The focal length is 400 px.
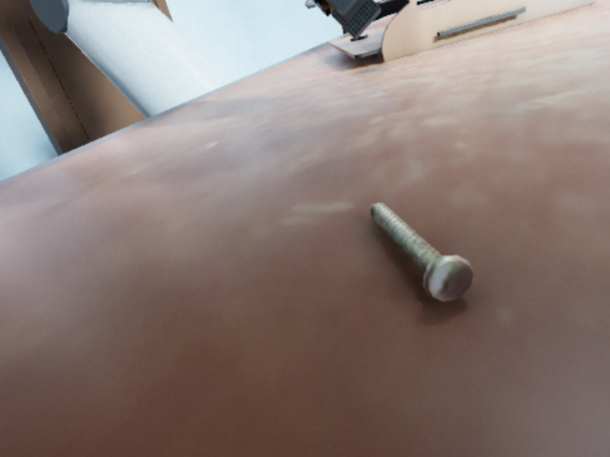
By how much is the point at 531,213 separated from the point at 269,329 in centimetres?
5.7

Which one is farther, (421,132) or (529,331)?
(421,132)

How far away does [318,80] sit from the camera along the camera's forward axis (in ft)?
1.034

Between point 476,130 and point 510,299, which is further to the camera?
point 476,130

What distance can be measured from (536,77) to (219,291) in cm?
16.0

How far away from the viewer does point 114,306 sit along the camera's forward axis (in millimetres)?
88

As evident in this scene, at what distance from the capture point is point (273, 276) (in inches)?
3.29

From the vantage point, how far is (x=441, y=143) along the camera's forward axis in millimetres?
128

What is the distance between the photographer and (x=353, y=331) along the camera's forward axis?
2.51 inches

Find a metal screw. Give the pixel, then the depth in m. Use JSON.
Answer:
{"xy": [457, 278], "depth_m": 0.062}

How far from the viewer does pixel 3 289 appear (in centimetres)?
11.1

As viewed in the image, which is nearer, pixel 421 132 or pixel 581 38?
pixel 421 132

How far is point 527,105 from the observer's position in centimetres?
13.9

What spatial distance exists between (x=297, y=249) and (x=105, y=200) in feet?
0.370

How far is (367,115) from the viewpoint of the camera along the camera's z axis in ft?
0.595

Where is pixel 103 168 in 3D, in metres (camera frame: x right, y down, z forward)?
(-0.118, -0.035, 0.227)

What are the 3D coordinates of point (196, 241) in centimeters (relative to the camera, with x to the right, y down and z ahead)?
(-3.0, 0.4, 10.8)

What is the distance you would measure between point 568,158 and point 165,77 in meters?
0.711
